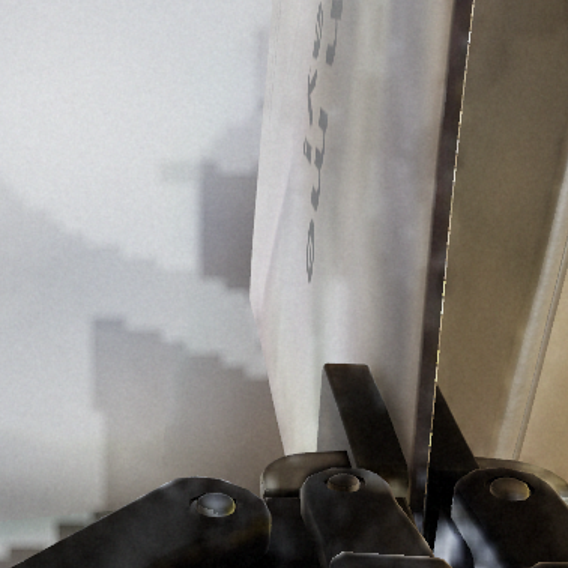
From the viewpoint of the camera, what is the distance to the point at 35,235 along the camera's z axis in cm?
167.1

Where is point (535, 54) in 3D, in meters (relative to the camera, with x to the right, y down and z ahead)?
(0.086, -0.078, 0.390)

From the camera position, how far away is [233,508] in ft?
0.392

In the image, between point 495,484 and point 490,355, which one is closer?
point 495,484

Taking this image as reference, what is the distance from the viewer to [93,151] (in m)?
1.646

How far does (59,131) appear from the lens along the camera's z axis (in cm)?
161.6

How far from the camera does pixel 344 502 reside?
4.78 inches

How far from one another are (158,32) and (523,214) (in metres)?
1.279

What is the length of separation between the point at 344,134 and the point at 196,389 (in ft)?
5.557

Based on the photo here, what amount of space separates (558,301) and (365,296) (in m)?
0.234

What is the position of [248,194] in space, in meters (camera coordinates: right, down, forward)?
(-0.057, -0.142, 1.763)

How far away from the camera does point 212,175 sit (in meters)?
1.727

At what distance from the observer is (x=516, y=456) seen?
42.3 cm

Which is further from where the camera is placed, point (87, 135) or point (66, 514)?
point (66, 514)

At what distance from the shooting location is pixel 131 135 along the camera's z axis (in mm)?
1656

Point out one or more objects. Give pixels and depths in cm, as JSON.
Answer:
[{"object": "white sign", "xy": [374, 220], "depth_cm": 17.2}]

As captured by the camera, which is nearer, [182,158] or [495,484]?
[495,484]
